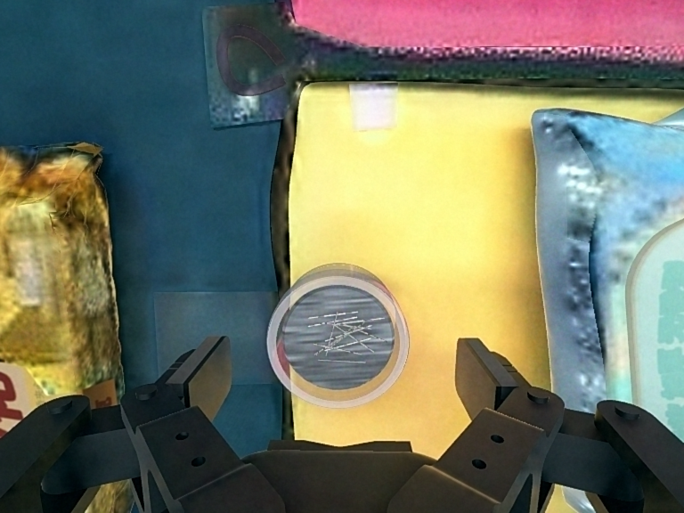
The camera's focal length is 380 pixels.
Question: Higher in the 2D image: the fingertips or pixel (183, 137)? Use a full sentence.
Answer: In the 2D image, pixel (183, 137) appears higher than the fingertips.

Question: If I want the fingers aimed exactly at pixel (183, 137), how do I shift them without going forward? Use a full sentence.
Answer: The gripper is lined up with pixel (183, 137) once it moves 8.0 centimeters to the left and 8.8 centimeters up.

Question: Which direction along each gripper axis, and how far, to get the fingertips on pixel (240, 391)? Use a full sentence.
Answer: The gripper should go 5.8 centimeters to the left, 4.9 centimeters down and 5.5 centimeters forward.

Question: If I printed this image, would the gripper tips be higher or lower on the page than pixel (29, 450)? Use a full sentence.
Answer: In the image, the gripper tips appear higher than pixel (29, 450).

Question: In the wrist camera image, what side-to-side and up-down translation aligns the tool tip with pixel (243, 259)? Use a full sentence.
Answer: Lining up the fingers on pixel (243, 259) means moving them 5.3 centimeters to the left and 2.6 centimeters up.

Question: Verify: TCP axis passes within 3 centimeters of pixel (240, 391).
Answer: nope

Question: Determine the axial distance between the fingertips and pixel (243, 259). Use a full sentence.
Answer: Looking down the gripper's axis, the fingertips are behind pixel (243, 259) by 5.6 centimeters.

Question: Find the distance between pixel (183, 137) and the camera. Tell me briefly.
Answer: The depth of pixel (183, 137) is 18.9 centimeters.

